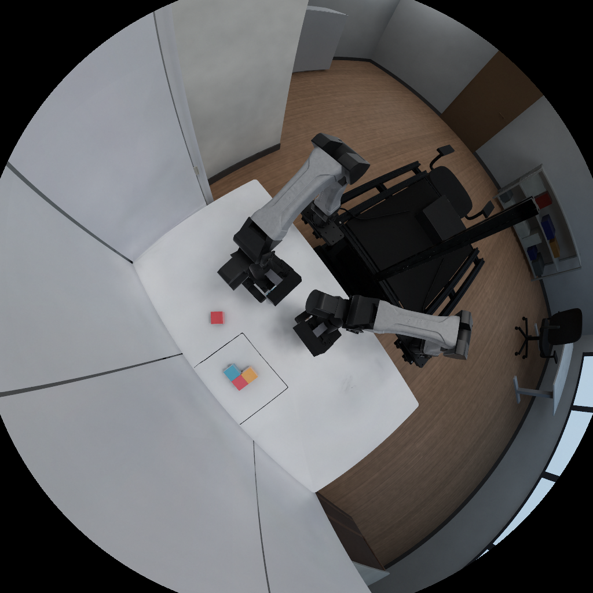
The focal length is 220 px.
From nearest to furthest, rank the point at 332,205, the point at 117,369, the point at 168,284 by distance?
1. the point at 117,369
2. the point at 332,205
3. the point at 168,284

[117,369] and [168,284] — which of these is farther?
[168,284]

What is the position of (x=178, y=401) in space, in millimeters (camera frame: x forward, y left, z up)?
(422, 277, -244)

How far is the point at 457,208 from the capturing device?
1.360 metres

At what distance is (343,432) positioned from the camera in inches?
28.36

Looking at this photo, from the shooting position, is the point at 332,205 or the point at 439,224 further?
the point at 439,224

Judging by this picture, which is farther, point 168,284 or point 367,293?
point 367,293

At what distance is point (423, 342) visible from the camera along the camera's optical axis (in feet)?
2.148

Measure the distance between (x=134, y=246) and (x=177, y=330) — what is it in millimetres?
344

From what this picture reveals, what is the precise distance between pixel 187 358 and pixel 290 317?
389 millimetres

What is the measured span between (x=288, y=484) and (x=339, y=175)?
88.9 cm

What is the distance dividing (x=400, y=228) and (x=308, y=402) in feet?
2.688

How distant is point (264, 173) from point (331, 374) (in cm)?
162.8

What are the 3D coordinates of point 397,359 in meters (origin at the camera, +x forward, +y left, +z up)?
(1.595, -0.814, -0.506)

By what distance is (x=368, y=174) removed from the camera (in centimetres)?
181.0

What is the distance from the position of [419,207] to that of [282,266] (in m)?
0.831

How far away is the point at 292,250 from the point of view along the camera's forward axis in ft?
2.574

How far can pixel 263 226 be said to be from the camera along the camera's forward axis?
14.77 inches

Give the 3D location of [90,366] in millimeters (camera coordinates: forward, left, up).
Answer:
(216, 311, -105)

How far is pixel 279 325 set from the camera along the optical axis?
74.1 centimetres

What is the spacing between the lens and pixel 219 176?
1.529 m

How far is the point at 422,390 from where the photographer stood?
160.0 cm

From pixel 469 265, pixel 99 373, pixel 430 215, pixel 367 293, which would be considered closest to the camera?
pixel 99 373
